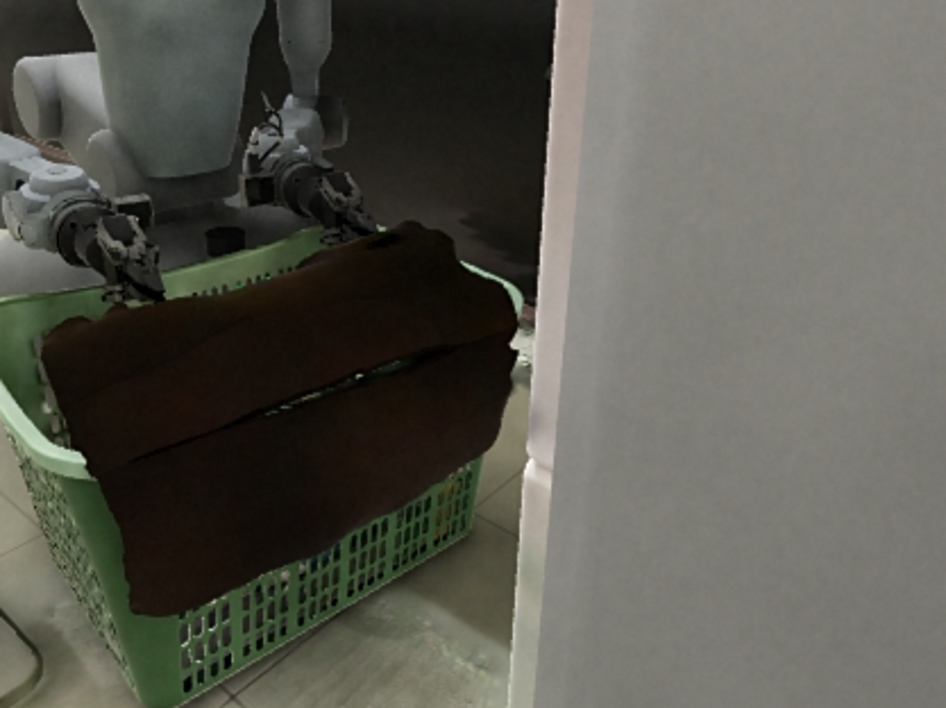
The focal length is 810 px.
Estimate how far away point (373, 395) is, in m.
0.733
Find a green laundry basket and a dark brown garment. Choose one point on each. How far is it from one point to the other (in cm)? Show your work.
Green laundry basket: pixel (150, 659), depth ≈ 75.8 cm
Dark brown garment: pixel (209, 520), depth ≈ 66.3 cm
Difference across the image ≈ 18.3 cm
Depth difference = 75.8 - 66.3 = 9.5 cm
Straight-line distance = √(difference across the image² + depth difference²) = √(18.3² + 9.5²) = 20.6 cm
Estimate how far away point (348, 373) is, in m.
0.727
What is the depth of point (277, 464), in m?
0.689
